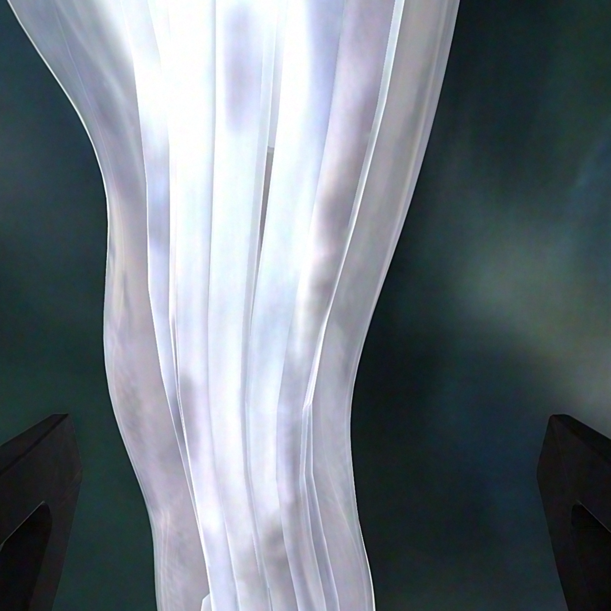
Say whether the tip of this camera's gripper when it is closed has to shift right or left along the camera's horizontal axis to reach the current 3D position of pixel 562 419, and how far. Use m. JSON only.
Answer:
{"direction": "right", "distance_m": 0.040}

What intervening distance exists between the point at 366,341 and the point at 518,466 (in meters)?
0.052

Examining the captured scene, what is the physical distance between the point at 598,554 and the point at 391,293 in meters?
0.058

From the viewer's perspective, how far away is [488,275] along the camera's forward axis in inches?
5.15

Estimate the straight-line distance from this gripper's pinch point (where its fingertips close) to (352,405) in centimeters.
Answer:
3.3

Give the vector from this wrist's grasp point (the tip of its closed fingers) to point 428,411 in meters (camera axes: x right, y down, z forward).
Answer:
(0.026, 0.000, 0.033)

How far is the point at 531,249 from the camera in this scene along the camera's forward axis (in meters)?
0.128

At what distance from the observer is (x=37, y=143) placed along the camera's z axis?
0.116 m

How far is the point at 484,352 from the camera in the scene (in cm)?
14.0

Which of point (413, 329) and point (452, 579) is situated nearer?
point (413, 329)

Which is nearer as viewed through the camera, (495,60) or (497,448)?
(495,60)

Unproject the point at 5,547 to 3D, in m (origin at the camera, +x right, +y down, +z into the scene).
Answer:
(-0.045, 0.036, 0.100)

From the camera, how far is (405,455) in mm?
155

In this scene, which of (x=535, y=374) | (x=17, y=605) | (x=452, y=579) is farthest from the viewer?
(x=452, y=579)

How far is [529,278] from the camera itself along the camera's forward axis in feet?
0.431

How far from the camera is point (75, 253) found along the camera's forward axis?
126 mm

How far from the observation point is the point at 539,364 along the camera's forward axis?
142 mm

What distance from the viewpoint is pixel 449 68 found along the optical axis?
4.35 inches

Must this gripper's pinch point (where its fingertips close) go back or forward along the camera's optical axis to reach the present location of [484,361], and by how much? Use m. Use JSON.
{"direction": "forward", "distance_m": 0.026}

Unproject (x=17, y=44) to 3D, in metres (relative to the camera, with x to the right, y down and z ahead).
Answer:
(-0.046, -0.042, 0.107)

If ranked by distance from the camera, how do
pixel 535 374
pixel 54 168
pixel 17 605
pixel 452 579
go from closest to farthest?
1. pixel 17 605
2. pixel 54 168
3. pixel 535 374
4. pixel 452 579

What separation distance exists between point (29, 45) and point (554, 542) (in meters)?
0.117

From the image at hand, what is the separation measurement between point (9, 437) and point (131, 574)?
51 millimetres

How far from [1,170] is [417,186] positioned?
0.074 metres

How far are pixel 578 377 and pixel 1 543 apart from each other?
11.4 cm

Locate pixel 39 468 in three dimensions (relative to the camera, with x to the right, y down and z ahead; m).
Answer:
(-0.039, 0.024, 0.098)
